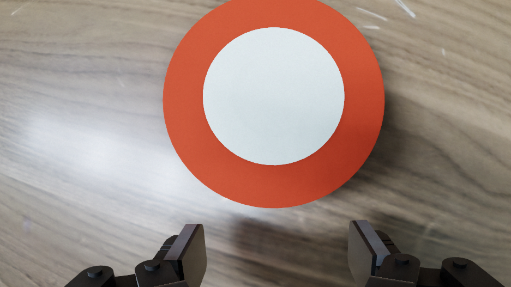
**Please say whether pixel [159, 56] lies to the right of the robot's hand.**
No.

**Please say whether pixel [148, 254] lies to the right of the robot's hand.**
No.

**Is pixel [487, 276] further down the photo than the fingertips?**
Yes.

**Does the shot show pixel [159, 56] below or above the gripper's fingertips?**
Above.

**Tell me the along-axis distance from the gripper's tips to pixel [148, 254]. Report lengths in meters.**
0.029

